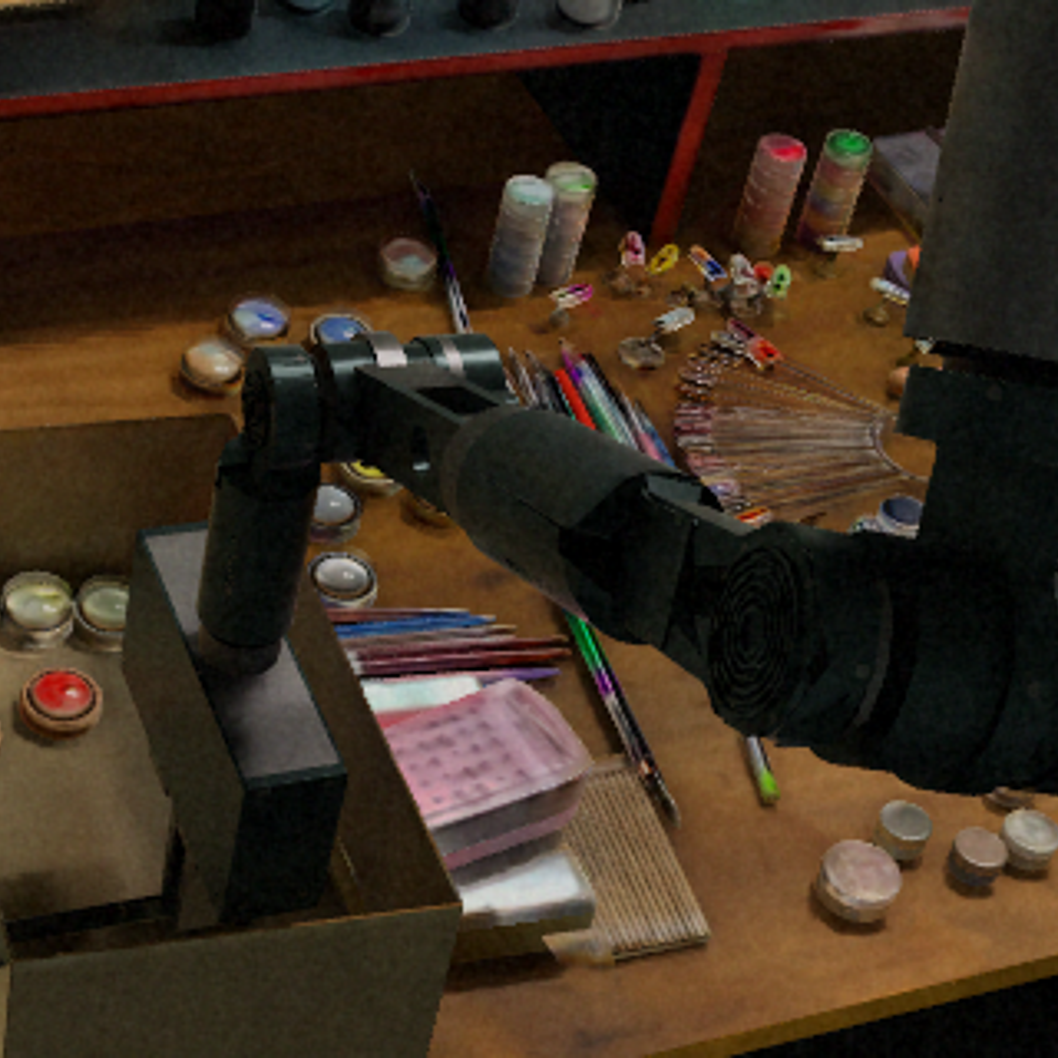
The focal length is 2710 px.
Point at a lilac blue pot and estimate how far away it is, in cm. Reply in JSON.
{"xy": [266, 312], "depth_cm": 153.9}
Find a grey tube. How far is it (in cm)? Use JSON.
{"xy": [517, 279], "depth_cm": 160.0}
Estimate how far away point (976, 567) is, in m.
0.71
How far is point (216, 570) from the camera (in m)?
1.06
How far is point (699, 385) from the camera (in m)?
1.57
